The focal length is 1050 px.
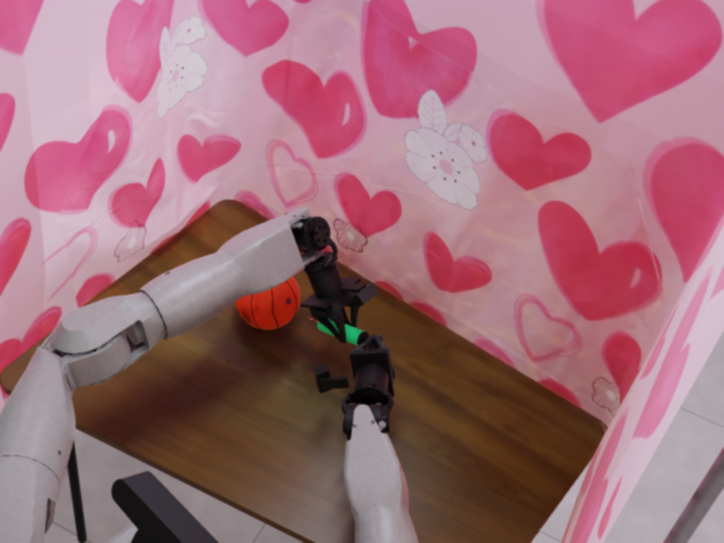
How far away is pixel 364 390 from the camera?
1.771 metres

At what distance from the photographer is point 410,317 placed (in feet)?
7.084

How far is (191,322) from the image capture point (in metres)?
1.732

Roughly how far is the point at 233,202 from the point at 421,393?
2.105 ft

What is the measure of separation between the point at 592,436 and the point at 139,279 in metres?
0.954

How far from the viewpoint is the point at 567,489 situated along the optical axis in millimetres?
1910

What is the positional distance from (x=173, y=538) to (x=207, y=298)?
63.8cm

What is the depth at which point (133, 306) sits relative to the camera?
5.526 feet

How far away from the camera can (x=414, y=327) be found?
2.141 meters

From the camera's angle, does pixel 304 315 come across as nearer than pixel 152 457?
No

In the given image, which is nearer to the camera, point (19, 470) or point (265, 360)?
point (19, 470)

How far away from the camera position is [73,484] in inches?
92.17

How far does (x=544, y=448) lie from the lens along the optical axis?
77.49 inches

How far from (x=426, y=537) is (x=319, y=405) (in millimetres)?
328

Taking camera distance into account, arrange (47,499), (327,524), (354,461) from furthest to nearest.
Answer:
(327,524) → (354,461) → (47,499)

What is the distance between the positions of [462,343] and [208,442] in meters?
0.559

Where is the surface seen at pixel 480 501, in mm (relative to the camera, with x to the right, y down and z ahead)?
(211, 411, 1869)

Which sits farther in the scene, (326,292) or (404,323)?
(404,323)

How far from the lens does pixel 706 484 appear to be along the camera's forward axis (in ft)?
3.629

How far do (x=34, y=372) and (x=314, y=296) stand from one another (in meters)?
0.543

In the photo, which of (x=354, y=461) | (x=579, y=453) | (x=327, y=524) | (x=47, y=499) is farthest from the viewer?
(x=579, y=453)

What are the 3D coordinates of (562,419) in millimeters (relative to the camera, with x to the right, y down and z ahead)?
(386, 286, 2020)

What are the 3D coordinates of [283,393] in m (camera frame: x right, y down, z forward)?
(-0.149, 0.231, 1.984)
